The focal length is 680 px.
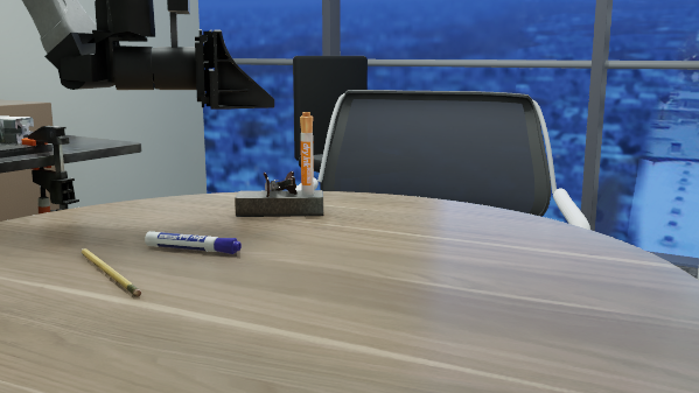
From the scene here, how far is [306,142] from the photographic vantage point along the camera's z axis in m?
0.967

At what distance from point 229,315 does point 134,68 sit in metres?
0.416

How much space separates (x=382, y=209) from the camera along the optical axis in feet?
3.331

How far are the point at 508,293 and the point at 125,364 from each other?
0.356 meters

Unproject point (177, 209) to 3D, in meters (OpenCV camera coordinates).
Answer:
(-0.257, 0.019, 1.016)

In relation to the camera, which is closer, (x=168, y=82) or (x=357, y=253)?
(x=357, y=253)

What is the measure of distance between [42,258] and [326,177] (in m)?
0.768

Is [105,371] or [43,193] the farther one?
[43,193]

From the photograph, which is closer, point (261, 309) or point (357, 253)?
point (261, 309)

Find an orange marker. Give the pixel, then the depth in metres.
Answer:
[308, 184], 0.979 metres

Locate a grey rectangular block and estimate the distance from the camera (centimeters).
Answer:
[257, 202], 96.4 centimeters

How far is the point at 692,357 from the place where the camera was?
0.514m

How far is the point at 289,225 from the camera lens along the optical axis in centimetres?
91.7

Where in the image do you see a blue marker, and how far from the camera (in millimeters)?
[201, 245], 788 millimeters

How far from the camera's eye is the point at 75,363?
50.7cm

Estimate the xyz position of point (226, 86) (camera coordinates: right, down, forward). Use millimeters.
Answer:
(-161, -144, 891)

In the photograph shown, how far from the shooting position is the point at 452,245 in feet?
2.693

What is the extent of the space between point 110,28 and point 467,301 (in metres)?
0.573

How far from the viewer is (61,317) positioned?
595 millimetres

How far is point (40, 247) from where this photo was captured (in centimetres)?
81.2

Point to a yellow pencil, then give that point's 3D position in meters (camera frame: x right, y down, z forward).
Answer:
[90,255], at (-0.289, 0.066, 0.755)
